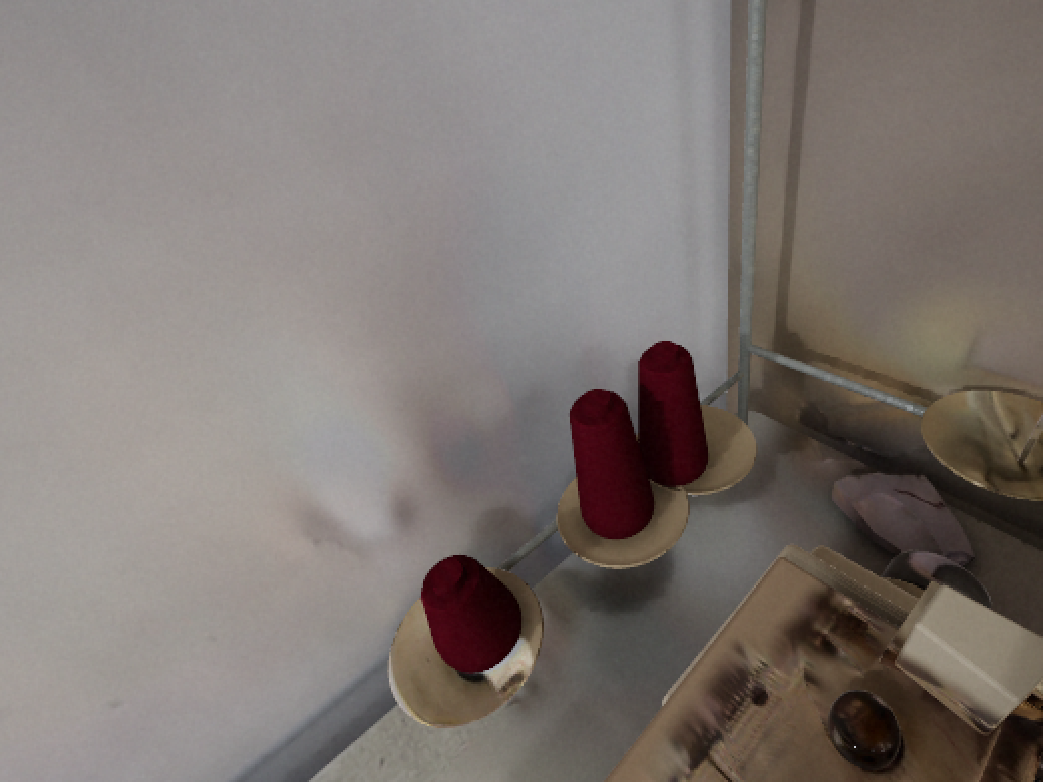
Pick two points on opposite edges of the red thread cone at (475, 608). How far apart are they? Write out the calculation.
Physical size ≈ 5.5 cm
Opposite edges: (431, 631), (511, 591)
Size in pixels = √((511 − 431)² + (631 − 591)²) = 89 px
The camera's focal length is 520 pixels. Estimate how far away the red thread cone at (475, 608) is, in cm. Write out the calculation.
Distance from the camera = focal length × physical size ÷ size in pixels = 520 × 5.5 ÷ 89 = 32.1 cm
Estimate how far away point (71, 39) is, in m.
0.213
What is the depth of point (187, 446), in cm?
30.2
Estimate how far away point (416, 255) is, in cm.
34.7
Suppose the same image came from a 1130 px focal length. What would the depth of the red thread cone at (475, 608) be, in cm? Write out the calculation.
Distance from the camera = focal length × physical size ÷ size in pixels = 1130 × 5.5 ÷ 89 = 69.8 cm
